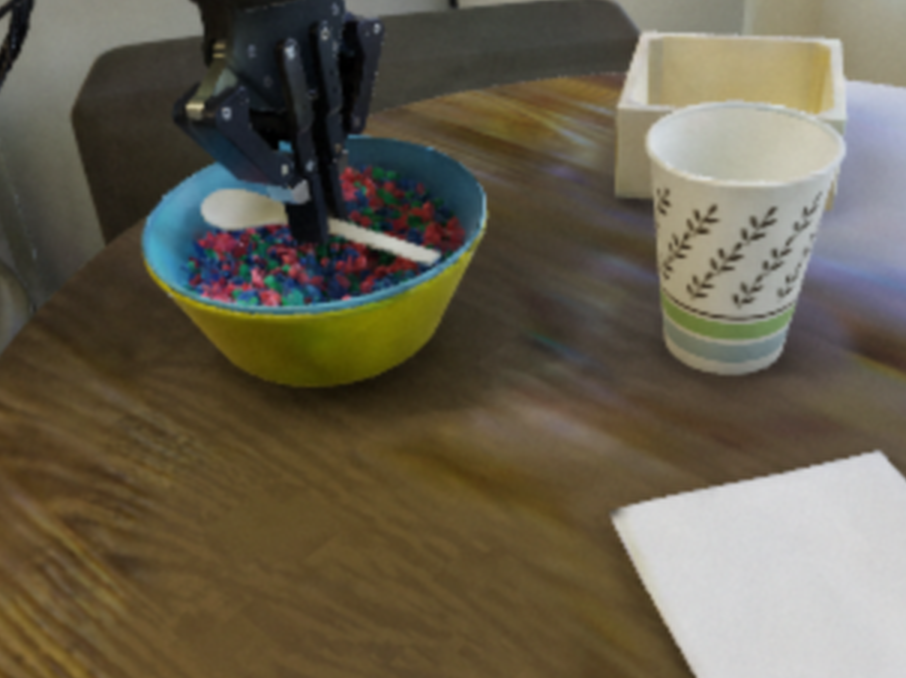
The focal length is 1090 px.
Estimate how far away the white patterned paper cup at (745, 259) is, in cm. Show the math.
Physical size ≈ 13.2 cm
Endpoints: (745, 102), (745, 372)
Size in pixels = 372 − 102 = 270 px
Depth = focal length × physical size / size in pixels = 1090 × 13.2 / 270 = 53.3 cm
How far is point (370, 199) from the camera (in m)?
0.609
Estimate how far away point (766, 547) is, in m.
0.443
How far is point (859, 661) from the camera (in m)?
0.395
